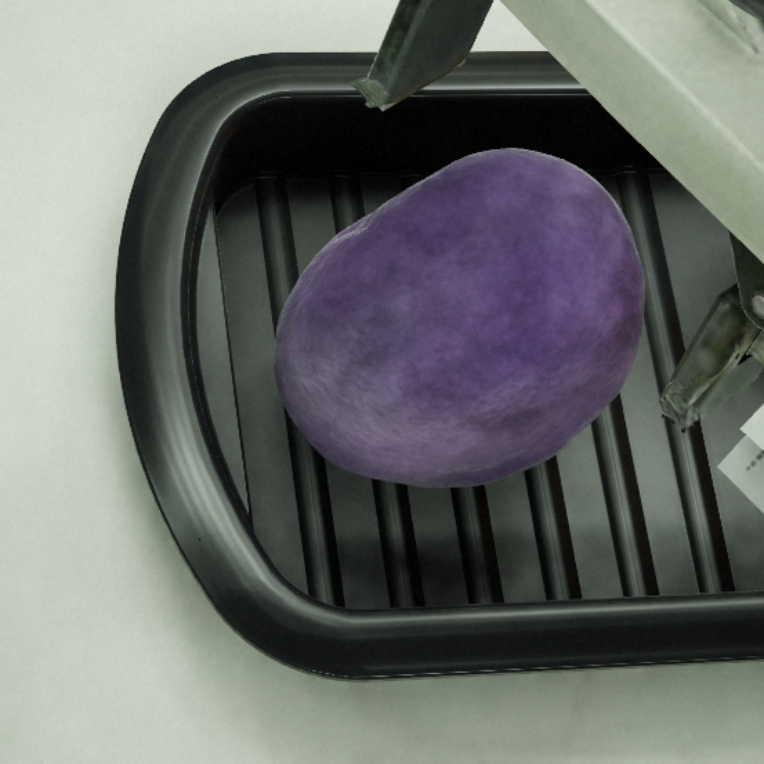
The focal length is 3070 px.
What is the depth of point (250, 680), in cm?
64.4
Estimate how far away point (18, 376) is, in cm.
66.9
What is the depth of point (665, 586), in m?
0.670
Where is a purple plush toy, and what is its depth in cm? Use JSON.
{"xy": [398, 366], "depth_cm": 61.0}
